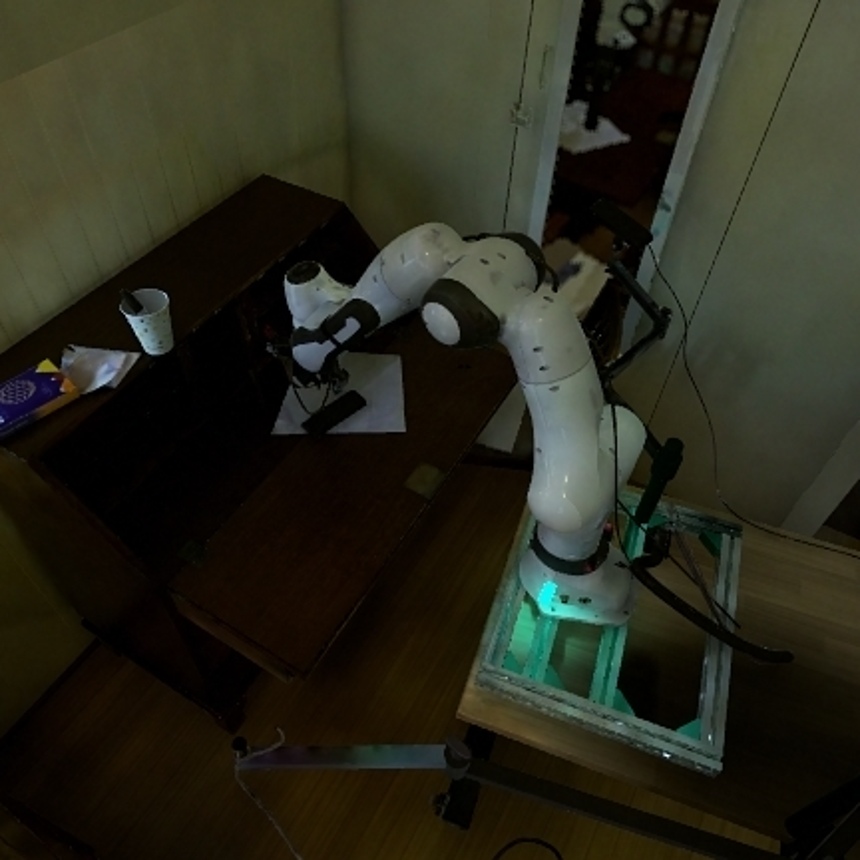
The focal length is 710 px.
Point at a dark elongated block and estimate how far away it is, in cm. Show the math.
Pixel: (315, 427)
Opposite edges: (307, 431), (360, 396)
Size in the image = sqrt((360 - 307)**2 + (431 - 396)**2) = 64 px
Actual size ~ 15.5 cm
Distance = focal length * actual size / size in the image = 710 * 15.5 / 64 = 172.0 cm
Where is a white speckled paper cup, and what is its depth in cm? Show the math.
Pixel: (156, 333)
Opposite edges: (136, 290), (170, 348)
Size in the image = sqrt((170 - 136)**2 + (348 - 290)**2) = 67 px
Actual size ~ 12.9 cm
Distance = focal length * actual size / size in the image = 710 * 12.9 / 67 = 136.7 cm
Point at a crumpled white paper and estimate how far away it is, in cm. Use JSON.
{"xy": [82, 369], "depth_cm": 140.2}
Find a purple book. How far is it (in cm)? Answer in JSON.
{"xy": [40, 385], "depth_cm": 134.0}
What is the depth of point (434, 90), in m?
1.976
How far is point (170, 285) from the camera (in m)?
1.593
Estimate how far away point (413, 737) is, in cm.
198.1
